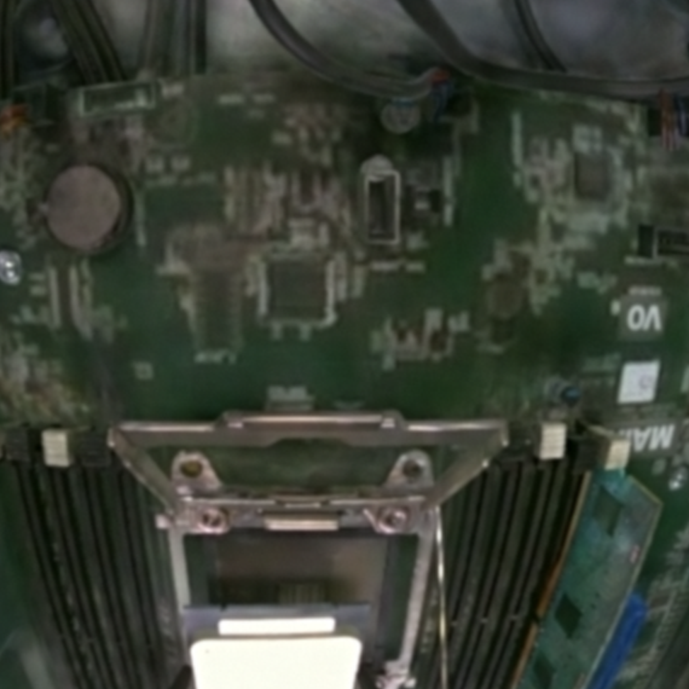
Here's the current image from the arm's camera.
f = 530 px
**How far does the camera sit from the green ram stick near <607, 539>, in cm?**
Estimated at 11.9 centimeters.

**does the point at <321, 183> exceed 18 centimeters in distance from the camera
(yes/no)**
No.

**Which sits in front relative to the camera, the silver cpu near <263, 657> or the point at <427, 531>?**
Looks like the silver cpu near <263, 657>.

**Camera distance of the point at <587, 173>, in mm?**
Roughly 119 millimeters.

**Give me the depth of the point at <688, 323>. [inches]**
Roughly 5.3 inches from the viewpoint.

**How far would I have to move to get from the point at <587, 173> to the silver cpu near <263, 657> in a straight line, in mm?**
Somewhere around 142 millimeters.

